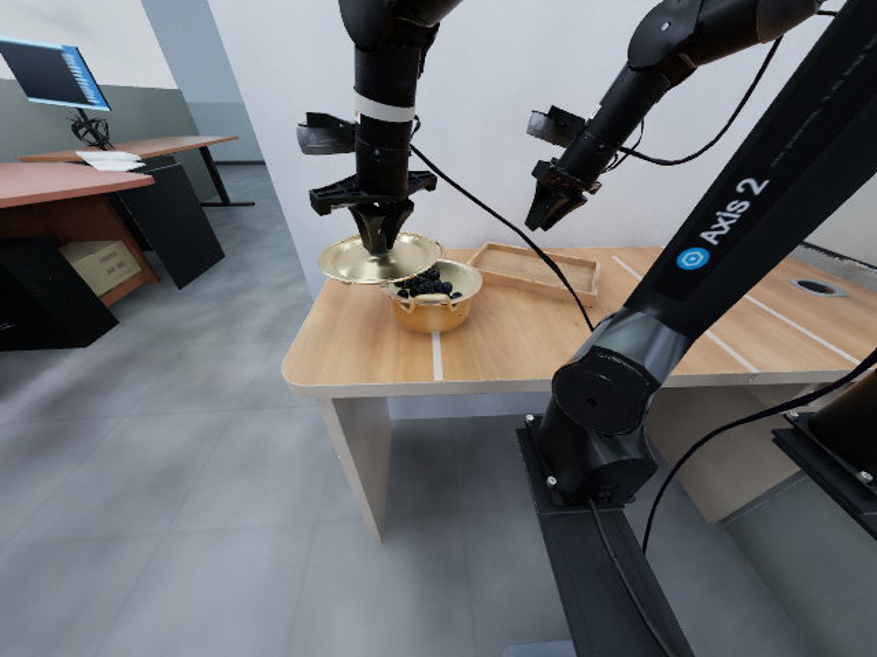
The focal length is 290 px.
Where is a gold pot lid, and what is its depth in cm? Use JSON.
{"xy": [402, 258], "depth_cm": 39.8}
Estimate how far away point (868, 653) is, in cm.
60.2
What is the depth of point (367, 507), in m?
0.70
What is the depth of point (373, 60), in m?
0.24
